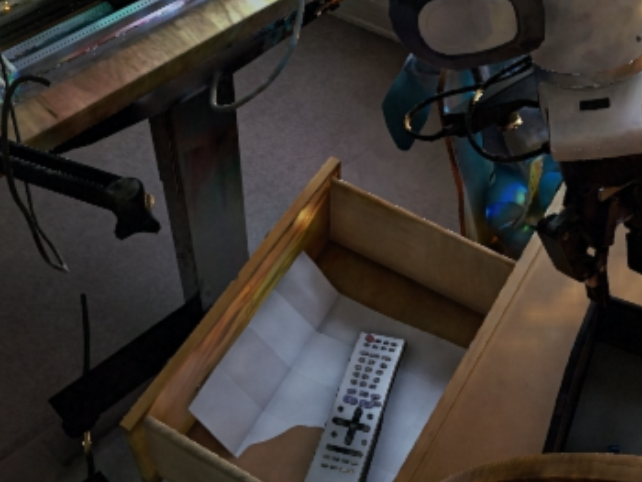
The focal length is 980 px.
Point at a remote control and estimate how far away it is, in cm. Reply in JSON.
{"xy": [323, 479], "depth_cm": 92.1}
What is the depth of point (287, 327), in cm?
103.0
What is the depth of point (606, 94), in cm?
67.6
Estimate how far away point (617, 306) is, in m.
0.845
